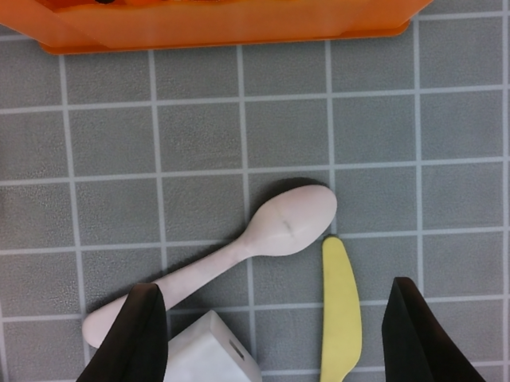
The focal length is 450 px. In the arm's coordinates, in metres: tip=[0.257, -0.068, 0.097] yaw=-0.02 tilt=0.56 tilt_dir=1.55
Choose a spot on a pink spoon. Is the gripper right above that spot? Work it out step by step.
Pink spoon: pixel (271, 228)
Spot straight below the gripper: (264, 225)
Error right in the image: about 0.004 m
Error up in the image: about -0.001 m
Image right, in the arm's axes = (cos(yaw), sin(yaw)) = (cos(-0.02), sin(-0.02)) = (1.000, -0.020)
Image up, in the arm's axes = (-sin(yaw), cos(yaw)) = (0.020, 1.000)
Move = error right * image right + error up * image up = 0.004 * (1.000, -0.020) + (-0.001) * (0.020, 1.000) = (0.004, -0.001) m
Goal = tip + move = (0.257, -0.068) + (0.004, -0.001) = (0.261, -0.069) m
Distance to move = sqrt(0.004^2 + (-0.001)^2) = 0.004 m
Lined up (within 0.02 m)? 0.004 < 0.02, so yes
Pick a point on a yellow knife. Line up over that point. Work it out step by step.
Yellow knife: pixel (345, 304)
Spot straight below the gripper: (264, 225)
Error right in the image: about 0.046 m
Error up in the image: about -0.045 m
Image right, in the arm's axes = (cos(yaw), sin(yaw)) = (cos(-0.02), sin(-0.02)) = (1.000, -0.020)
Image up, in the arm's axes = (-sin(yaw), cos(yaw)) = (0.020, 1.000)
Move = error right * image right + error up * image up = 0.046 * (1.000, -0.020) + (-0.045) * (0.020, 1.000) = (0.045, -0.046) m
Goal = tip + move = (0.257, -0.068) + (0.045, -0.046) = (0.302, -0.114) m
Distance to move = sqrt(0.045^2 + (-0.046)^2) = 0.064 m
Lined up before moving (within 0.02 m)? 0.064 >= 0.02, so no
